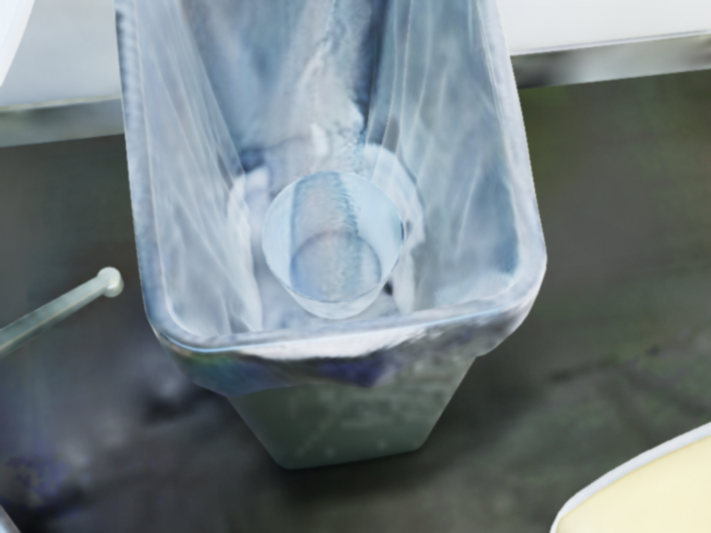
<question>Tell me the distance from the viewpoint to the plastic tub located at (x=318, y=251). (in metres) Leave out the unit.</question>
<answer>1.53</answer>
<question>Camera distance of point (x=167, y=67)? (in metres) Leave out the unit.</question>
<answer>1.12</answer>
<question>What is the distance between the camera and point (x=591, y=448)? (in metres) Leave out the unit.</question>
<answer>1.66</answer>
<question>Point (x=163, y=386) and point (x=364, y=301): which is further from the camera?</question>
<answer>point (x=163, y=386)</answer>
